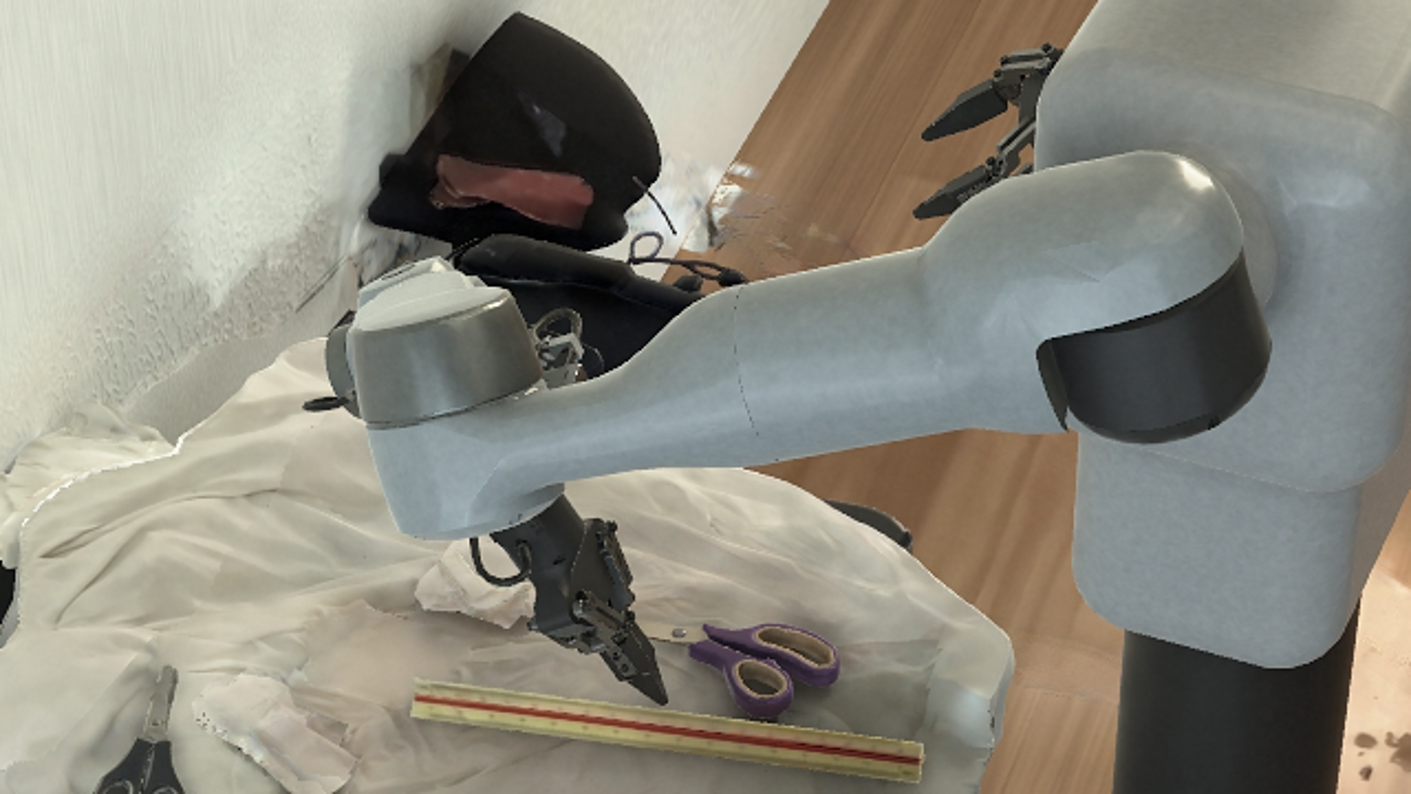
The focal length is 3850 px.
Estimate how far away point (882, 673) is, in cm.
245.2
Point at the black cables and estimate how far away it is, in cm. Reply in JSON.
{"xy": [728, 281], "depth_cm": 292.6}
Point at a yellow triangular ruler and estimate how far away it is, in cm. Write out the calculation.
Location: (841, 746)
Edges: (414, 698), (921, 763)
Apparent span = √((921 - 414)² + (763 - 698)²) = 511 px
True span ≈ 32.3 cm
Depth = focal length · true span / apparent span = 3850 · 32.3 / 511 = 243.4 cm
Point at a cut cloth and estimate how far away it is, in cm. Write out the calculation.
Location: (322, 770)
Edges: (259, 732), (341, 787)
Apparent span = √((341 - 259)² + (787 - 732)²) = 99 px
True span ≈ 6.3 cm
Depth = focal length · true span / apparent span = 3850 · 6.3 / 99 = 245.0 cm
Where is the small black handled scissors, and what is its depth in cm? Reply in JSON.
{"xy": [120, 775], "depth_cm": 234.9}
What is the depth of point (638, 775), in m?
2.390
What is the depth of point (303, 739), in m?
2.396
